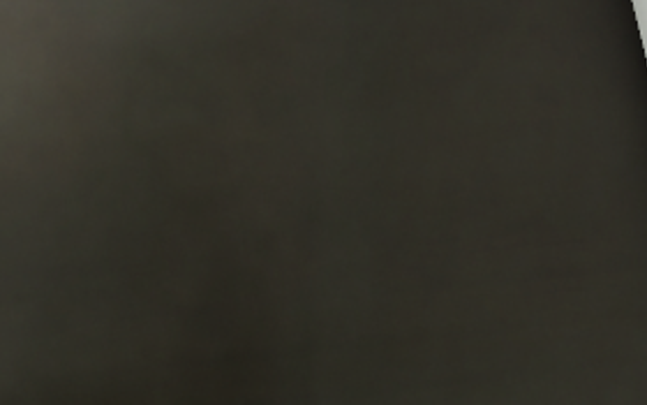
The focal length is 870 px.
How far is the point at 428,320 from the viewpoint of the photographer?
0.476 ft

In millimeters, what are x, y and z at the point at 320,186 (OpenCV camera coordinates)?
(-1, -3, 145)

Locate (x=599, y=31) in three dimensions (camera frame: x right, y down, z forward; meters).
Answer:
(0.045, -0.028, 0.153)

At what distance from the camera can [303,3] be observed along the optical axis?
14.8 cm

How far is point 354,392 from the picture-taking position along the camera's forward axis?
14.3 centimetres

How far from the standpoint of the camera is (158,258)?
0.14m

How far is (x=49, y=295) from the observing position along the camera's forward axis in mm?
139

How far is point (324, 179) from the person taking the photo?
14.6 centimetres

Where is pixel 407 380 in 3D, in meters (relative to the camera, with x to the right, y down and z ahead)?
(0.014, 0.029, 0.144)

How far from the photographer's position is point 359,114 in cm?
14.7

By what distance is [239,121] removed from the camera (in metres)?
0.14

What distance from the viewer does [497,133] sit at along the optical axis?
150mm

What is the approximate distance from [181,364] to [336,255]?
0.102 feet
